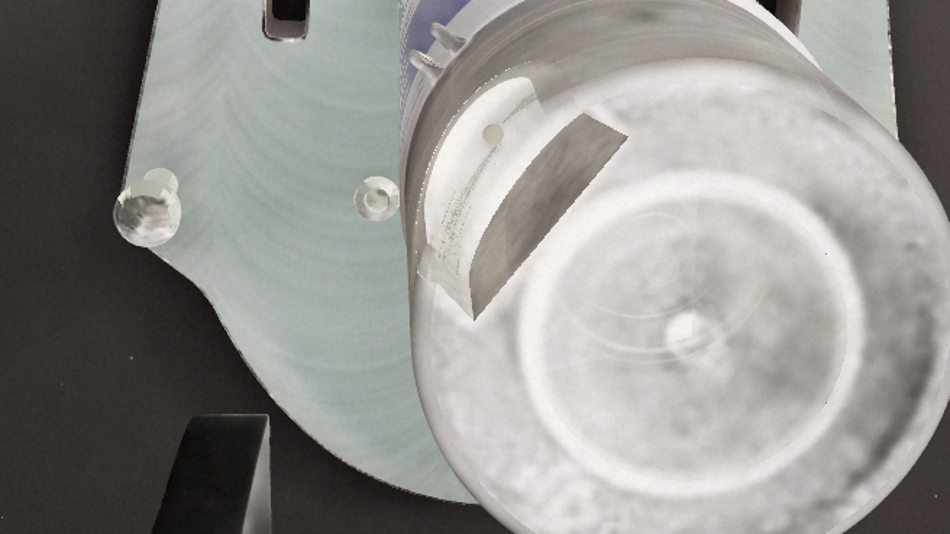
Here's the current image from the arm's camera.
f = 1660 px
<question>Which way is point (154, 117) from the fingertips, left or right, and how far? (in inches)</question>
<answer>Approximately 3.5 in left.</answer>
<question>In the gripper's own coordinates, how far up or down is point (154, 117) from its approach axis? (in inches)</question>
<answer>Go 0.8 in down.</answer>
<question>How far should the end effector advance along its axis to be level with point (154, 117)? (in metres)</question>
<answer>Point (154, 117) is 0.218 m ahead.</answer>
